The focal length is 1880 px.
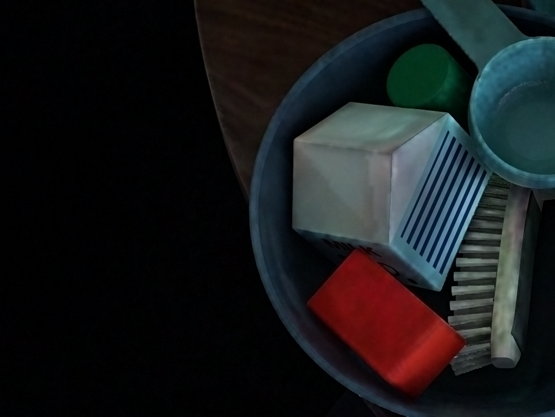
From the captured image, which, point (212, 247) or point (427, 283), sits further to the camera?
point (212, 247)

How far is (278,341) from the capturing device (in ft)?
6.263

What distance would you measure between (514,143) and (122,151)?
1.252m

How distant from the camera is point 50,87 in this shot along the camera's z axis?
2.025m

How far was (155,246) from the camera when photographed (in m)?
1.953

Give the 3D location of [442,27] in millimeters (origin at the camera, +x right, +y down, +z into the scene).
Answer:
(67, -74, 768)

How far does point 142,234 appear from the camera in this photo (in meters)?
1.959

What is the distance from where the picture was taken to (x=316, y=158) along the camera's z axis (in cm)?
74.5

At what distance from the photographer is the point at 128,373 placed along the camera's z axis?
190.8 cm

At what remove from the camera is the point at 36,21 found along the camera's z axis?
205.3 centimetres

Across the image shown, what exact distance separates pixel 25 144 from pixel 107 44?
0.465 feet

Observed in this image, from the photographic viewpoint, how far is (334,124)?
0.756m

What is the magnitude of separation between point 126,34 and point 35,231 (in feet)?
0.792

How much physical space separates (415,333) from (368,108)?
10.3 cm

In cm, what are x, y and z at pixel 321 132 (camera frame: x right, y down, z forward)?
(1.7, -3.0, 75.1)

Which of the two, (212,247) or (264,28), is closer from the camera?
(264,28)
